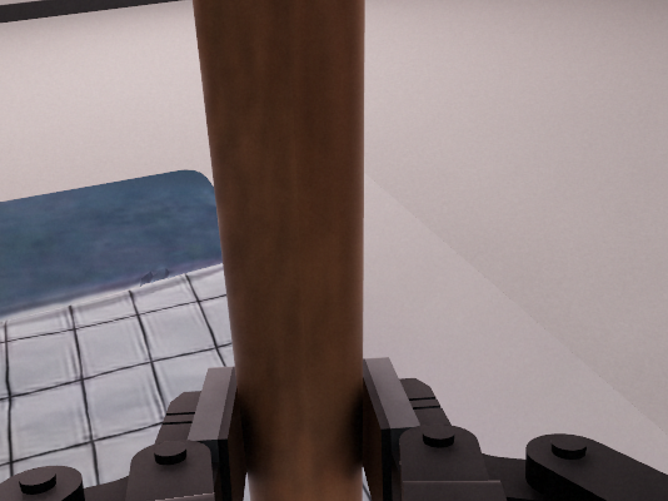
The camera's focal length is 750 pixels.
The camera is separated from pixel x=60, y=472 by 0.109 metres.
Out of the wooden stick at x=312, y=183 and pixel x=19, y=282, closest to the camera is the wooden stick at x=312, y=183.
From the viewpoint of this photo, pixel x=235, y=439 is 0.134 metres away.
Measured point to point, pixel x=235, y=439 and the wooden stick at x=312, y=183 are 0.052 metres apart.
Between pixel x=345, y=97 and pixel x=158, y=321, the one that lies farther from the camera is pixel x=158, y=321.
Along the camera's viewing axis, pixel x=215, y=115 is 0.108 metres out.
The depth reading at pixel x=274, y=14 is 0.096 metres.
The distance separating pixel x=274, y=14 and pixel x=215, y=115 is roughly 0.019 metres.
